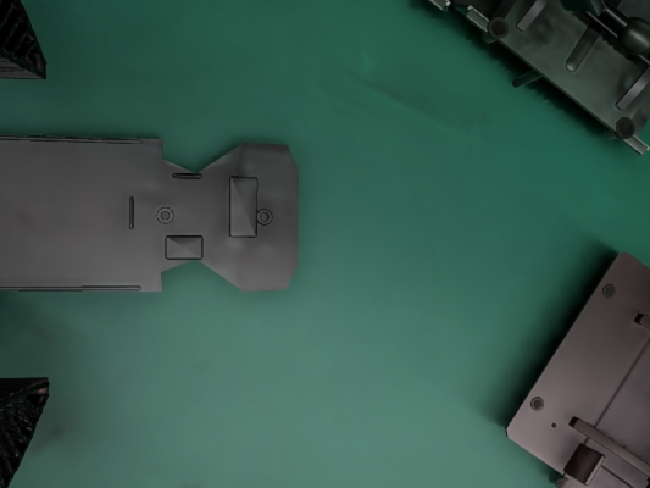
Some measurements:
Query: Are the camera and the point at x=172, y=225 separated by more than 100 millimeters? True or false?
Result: True.
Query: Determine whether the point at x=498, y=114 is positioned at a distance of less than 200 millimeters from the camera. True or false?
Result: False.
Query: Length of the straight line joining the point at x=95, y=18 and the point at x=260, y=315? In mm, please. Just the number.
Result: 103
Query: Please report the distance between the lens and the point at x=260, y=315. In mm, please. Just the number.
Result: 237
